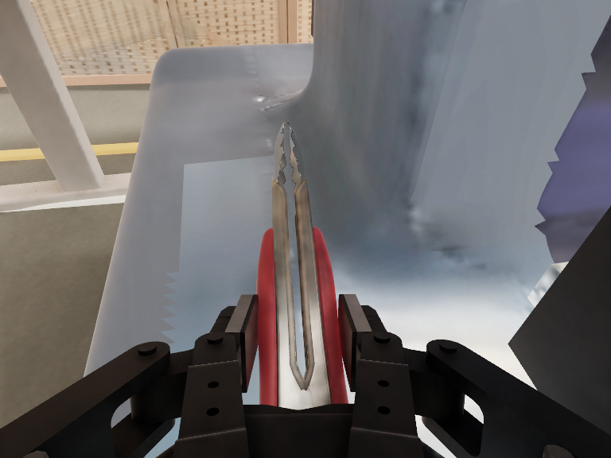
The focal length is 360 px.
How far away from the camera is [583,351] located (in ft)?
0.416

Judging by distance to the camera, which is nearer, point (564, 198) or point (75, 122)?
point (564, 198)

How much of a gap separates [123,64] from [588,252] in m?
1.466

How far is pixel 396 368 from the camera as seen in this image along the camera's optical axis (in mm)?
87

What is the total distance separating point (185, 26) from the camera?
1.201 meters

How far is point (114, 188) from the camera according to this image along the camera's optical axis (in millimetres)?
827

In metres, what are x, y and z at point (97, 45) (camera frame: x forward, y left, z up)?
(1.215, 0.695, 0.613)

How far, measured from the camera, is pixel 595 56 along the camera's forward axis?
0.161 m

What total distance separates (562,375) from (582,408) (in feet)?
0.038

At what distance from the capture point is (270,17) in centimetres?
125.5

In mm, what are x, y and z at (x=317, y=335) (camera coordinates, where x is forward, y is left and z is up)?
(141, -4, -41)

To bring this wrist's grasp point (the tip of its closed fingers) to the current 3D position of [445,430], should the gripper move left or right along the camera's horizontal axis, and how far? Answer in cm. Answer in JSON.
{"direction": "right", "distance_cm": 4.2}

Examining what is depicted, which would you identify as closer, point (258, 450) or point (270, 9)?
point (258, 450)

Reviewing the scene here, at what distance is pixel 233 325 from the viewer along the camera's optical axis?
0.123 m

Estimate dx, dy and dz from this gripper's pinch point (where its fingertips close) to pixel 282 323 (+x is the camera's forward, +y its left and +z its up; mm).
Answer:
(-7, 7, 1)

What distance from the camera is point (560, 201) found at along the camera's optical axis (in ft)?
0.726

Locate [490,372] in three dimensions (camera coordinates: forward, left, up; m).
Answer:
(0.094, -0.048, -0.037)

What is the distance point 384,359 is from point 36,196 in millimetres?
937

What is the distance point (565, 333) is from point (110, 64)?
1490 mm

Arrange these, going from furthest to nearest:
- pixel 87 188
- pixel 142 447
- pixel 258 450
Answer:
1. pixel 87 188
2. pixel 142 447
3. pixel 258 450

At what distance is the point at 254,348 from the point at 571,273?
0.119m

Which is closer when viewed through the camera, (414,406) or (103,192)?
(414,406)

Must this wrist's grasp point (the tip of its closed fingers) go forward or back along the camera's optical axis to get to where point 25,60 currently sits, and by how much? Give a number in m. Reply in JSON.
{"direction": "forward", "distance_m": 0.481}

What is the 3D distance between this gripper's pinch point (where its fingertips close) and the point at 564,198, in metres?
0.184

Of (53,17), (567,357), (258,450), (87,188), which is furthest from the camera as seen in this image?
(53,17)

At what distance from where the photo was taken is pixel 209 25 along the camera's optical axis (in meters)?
1.217

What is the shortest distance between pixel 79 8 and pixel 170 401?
1.442m
